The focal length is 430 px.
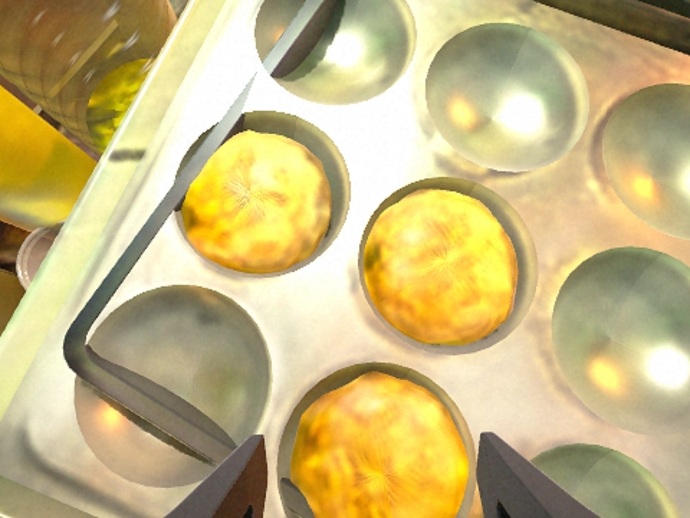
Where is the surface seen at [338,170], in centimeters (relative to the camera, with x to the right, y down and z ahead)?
(-0.2, -3.4, 16.5)

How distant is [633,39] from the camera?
0.566ft

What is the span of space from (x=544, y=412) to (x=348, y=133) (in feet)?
0.392

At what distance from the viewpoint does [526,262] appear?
15.7 cm

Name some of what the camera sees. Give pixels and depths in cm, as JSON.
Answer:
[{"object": "round snack", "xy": [380, 417], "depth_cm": 14.0}]

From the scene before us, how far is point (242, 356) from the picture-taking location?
158 mm

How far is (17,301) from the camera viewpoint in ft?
0.889

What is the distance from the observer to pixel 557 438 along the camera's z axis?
14.1cm

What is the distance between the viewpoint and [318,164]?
16.4cm

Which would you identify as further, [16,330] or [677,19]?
[677,19]

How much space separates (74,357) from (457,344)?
5.09 inches

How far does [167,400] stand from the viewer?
0.486ft

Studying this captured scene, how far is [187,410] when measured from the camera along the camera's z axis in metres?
0.150

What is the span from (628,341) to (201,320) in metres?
0.163

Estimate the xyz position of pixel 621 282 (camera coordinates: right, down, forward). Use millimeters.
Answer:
(107, 9, 164)

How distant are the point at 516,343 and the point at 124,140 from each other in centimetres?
15.3

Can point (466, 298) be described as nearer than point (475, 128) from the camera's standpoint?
Yes
